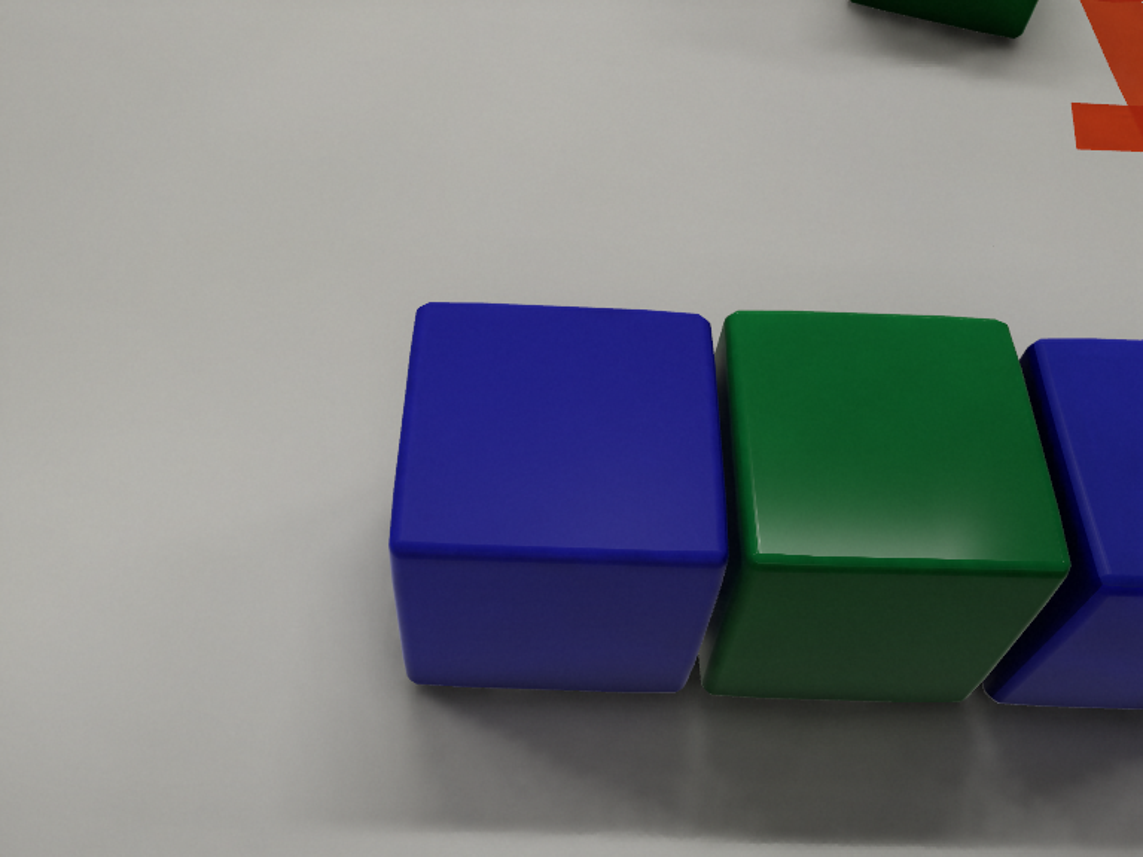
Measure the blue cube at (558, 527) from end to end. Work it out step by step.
True size: about 6.7 cm
Endpoints: (552, 690), (568, 306)
Size in the image = sqrt((568 - 552)^2 + (690 - 306)^2) = 384 px
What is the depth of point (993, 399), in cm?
18.8
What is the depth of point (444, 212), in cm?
27.5
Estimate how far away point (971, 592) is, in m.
0.17
